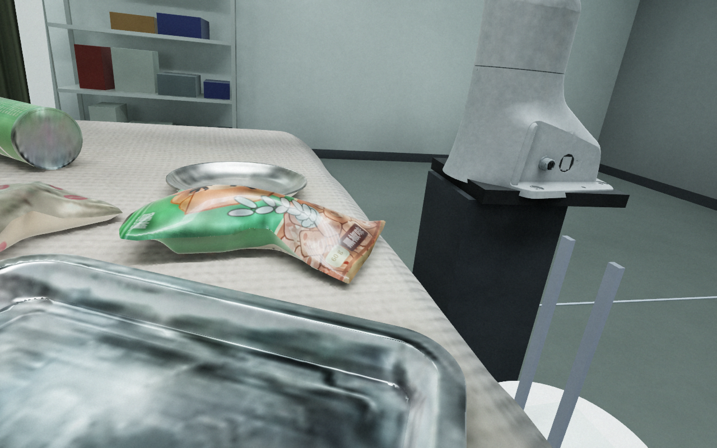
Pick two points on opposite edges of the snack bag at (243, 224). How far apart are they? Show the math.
Actual size: about 16.4 cm
Edge pixels: (141, 207), (372, 247)
Apparent size = sqrt((372 - 141)^2 + (247 - 207)^2) = 234 px
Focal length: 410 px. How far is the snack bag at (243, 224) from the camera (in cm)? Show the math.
Distance from the camera = focal length * actual size / apparent size = 410 * 16.4 / 234 = 28.7 cm
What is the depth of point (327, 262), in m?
0.27
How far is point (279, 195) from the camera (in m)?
0.30
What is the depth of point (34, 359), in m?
0.18
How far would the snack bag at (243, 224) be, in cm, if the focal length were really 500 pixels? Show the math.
Distance from the camera = focal length * actual size / apparent size = 500 * 16.4 / 234 = 35.0 cm
